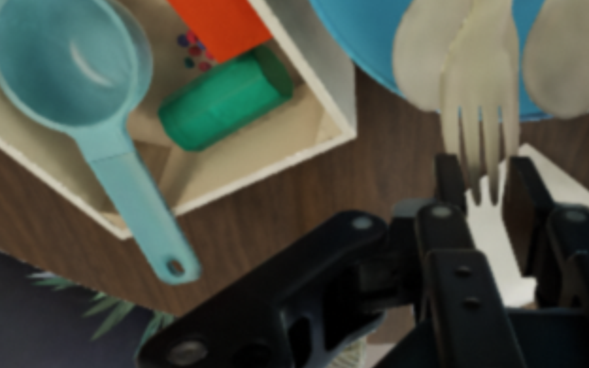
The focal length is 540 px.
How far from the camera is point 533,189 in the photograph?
133mm

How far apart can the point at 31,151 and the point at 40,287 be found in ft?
3.788

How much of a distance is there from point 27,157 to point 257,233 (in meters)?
0.149

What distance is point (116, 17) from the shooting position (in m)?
0.238

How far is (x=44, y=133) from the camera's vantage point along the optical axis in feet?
0.894

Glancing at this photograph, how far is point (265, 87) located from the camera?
25.9 cm

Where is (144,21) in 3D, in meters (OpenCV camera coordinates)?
(-0.065, -0.075, 0.275)

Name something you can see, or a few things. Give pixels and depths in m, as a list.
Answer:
- wooden fork [489, 21]: 0.146 m
- green block [257, 66]: 0.257 m
- teal scoop [102, 55]: 0.278 m
- wooden spoon [582, 34]: 0.206 m

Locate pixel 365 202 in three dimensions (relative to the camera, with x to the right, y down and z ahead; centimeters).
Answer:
(4.8, 1.2, 34.8)

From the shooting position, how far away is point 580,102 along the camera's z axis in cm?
20.9

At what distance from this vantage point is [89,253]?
394 mm

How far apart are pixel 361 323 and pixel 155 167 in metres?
0.210

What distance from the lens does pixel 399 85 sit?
0.208 m

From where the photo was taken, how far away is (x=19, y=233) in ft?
1.260

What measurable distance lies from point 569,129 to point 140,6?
0.236m
